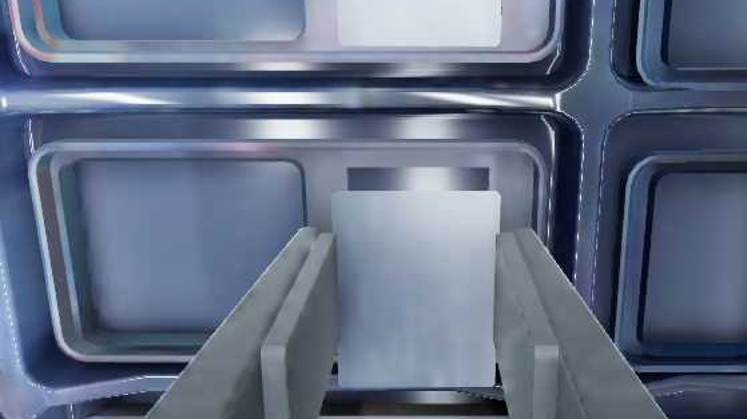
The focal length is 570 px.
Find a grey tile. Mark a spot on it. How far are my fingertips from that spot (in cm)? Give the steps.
Where the fingertips would meet: at (416, 286), depth ~ 11.1 cm
Grey tile: at (389, 302), depth ~ 11.1 cm
Forward = object depth - fingertip depth = 11.1 - 11.1 = 0.0 cm
Right of the fingertips ~ -0.5 cm
Down from the fingertips ~ 0.3 cm
Total distance = sqrt(forward**2 + right**2 + down**2) = sqrt(0.0**2 + (-0.5)**2 + 0.3**2) = 0.6 cm
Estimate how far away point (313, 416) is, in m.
0.086
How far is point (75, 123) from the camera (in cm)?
11.9
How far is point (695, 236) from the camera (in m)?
0.125
